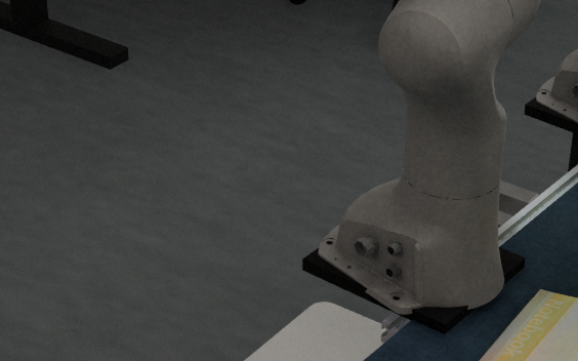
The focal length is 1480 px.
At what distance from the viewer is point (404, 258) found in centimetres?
165.6

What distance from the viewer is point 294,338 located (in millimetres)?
2545

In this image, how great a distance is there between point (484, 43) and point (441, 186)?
0.19m

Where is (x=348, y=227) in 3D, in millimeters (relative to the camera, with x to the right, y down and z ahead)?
(69, 54, 1715)

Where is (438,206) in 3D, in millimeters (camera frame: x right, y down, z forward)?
(162, 28, 1610)

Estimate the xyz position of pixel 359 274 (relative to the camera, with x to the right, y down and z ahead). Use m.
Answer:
(0.081, 0.108, 1.707)

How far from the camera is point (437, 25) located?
1.44 metres

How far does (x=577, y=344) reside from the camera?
5.226ft

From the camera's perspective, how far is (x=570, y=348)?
1.59 m

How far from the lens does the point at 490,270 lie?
5.471 ft

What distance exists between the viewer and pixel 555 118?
6.711 feet

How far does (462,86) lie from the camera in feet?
4.85

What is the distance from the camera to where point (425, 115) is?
154.5 cm
